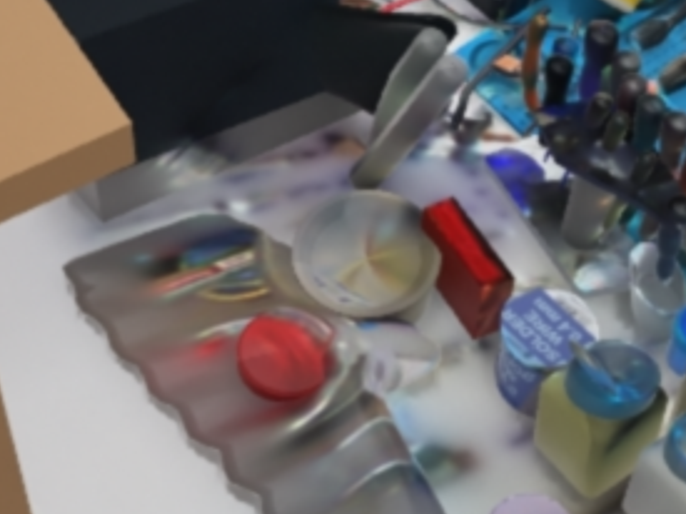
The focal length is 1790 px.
**Which has the lower depth value, the spot at pixel <572, 6> or the spot at pixel <113, 86>?**
the spot at pixel <113, 86>

**Estimate how far from the lens the spot at pixel <555, 218> is.**
1.023 m

**distance from camera to the spot at pixel <497, 300>?**
0.962 m

**Measure how far the spot at pixel <572, 6> and the spot at pixel <113, 86> are from each other.**
0.331 m

